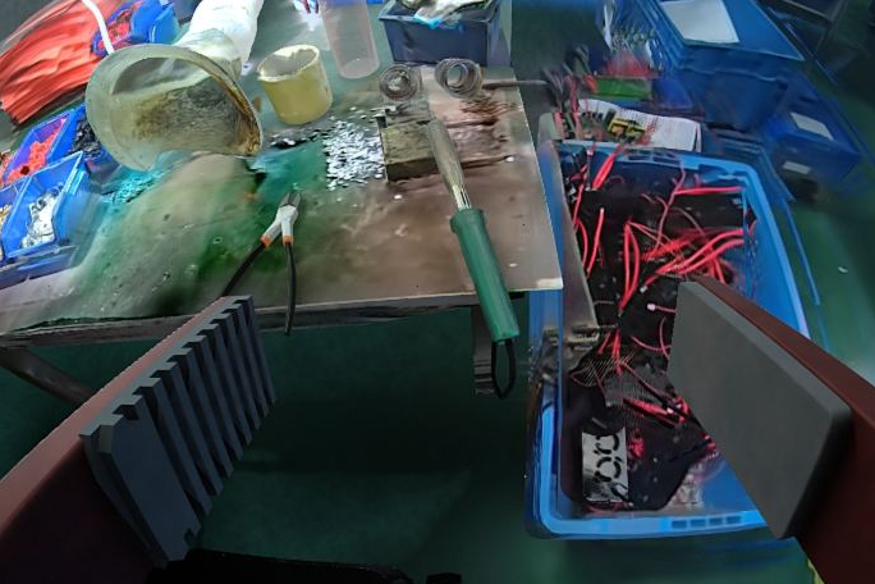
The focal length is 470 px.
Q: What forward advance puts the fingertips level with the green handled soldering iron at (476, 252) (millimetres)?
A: ~294 millimeters
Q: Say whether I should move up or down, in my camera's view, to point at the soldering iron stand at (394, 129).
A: up
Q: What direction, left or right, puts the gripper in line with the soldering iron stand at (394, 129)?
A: left
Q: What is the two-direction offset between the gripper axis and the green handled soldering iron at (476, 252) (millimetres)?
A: right by 8 millimeters, then down by 61 millimeters
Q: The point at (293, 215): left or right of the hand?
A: left
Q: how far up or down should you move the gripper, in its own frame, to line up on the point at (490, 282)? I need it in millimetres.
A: down by 80 millimeters
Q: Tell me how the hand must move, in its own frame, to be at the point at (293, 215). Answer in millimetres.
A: left by 164 millimeters, then down by 37 millimeters, then forward by 358 millimeters
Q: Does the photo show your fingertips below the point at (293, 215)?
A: yes
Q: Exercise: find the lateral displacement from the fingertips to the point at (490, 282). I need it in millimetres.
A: right by 19 millimeters
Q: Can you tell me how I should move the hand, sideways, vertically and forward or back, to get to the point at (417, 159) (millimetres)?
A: left by 46 millimeters, then up by 9 millimeters, then forward by 389 millimeters
